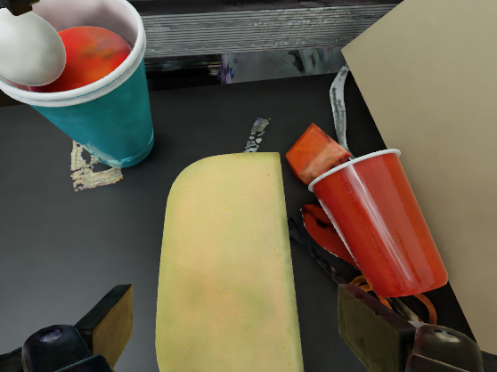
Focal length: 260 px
Q: How long is the red cup at (362, 189)?
1) 173 millimeters 2) 52 millimeters 3) 95 millimeters
A: 3) 95 millimeters
Q: Which of the yellow sponge and the red cup at (362, 189) is the camera farther from?
1) the red cup 2) the yellow sponge
A: 1) the red cup
